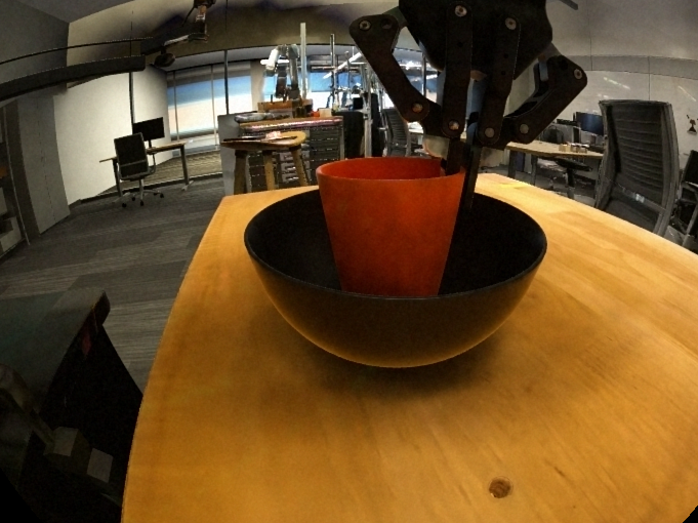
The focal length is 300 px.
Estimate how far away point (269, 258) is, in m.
0.178
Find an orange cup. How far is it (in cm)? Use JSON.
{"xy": [401, 244], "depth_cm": 13.1}
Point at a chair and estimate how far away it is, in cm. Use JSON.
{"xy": [633, 159], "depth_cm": 89.0}
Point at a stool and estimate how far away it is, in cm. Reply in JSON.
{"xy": [293, 144], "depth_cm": 103.1}
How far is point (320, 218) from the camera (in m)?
0.234
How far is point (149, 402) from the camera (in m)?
0.109
